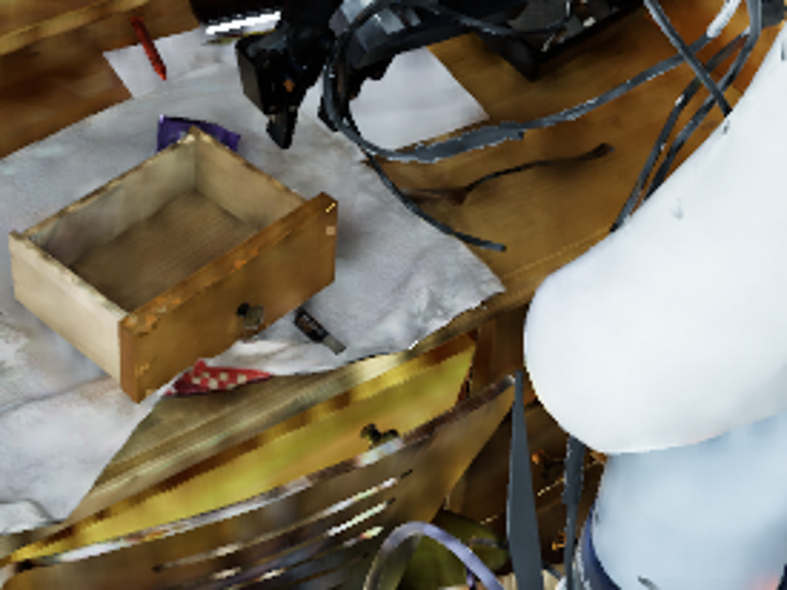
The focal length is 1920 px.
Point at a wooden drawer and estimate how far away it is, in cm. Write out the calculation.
Position in the image: (224, 244)
Opposite edges: (53, 329), (291, 192)
Span in the image = √((291 - 53)² + (329 - 192)²) = 275 px
Actual span ≈ 21.1 cm
Distance from the camera = focal length × actual span / span in the image = 1920 × 21.1 / 275 = 147.3 cm
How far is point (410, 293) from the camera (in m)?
1.498
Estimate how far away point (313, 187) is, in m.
1.594
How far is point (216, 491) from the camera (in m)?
1.464
